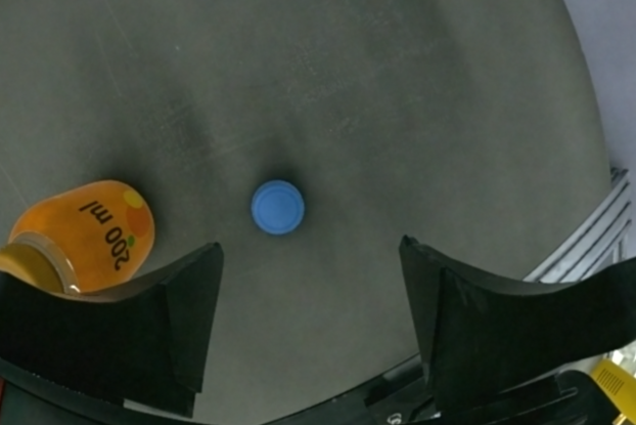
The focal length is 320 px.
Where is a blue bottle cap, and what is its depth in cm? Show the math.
Pixel: (286, 207)
Endpoints: (277, 180), (277, 234)
Apparent span = 234 − 180 = 54 px
Real span ≈ 3.4 cm
Distance from the camera = focal length × real span / apparent span = 320 × 3.4 / 54 = 20.1 cm
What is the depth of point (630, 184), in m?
0.28
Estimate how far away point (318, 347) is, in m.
0.23
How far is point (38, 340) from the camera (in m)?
0.04
